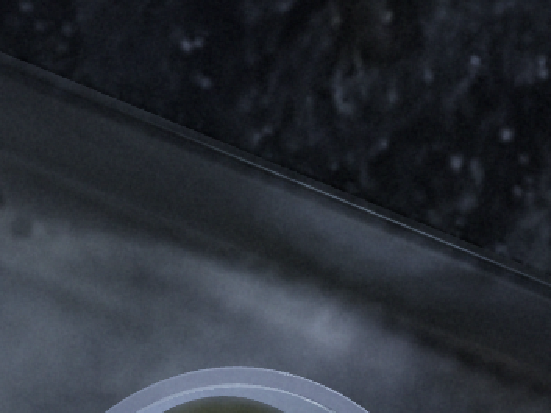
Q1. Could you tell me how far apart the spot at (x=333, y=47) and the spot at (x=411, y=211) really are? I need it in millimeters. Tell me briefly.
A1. The Euclidean distance from the spot at (x=333, y=47) to the spot at (x=411, y=211) measures 34 mm.

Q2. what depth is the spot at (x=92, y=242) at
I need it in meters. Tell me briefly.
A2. From the viewpoint of this photo, the spot at (x=92, y=242) is 0.260 m away.

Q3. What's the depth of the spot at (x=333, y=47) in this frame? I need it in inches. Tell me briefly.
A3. From where the picture was taken, the spot at (x=333, y=47) is about 5.7 in away.

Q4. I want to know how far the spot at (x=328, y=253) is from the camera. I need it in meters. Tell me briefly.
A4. The distance from the camera to the spot at (x=328, y=253) is 0.191 m.

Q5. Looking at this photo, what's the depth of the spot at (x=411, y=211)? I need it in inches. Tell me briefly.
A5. Looking through the camera, the spot at (x=411, y=211) is about 5.5 in away.

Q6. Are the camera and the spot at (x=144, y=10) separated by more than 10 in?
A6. no

